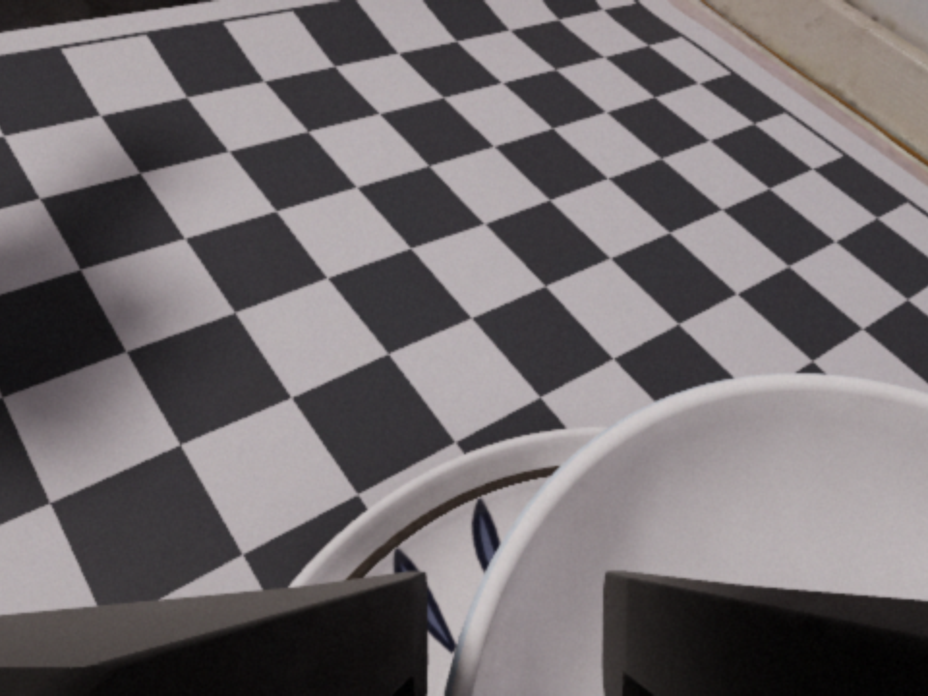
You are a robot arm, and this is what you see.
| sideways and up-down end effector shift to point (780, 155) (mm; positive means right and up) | +156, +98 |
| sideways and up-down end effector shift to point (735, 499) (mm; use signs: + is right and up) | +38, +4 |
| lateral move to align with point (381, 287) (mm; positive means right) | -49 |
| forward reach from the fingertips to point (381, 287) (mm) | 223 |
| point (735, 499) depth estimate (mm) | 132 |
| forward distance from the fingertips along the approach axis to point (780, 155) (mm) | 350 |
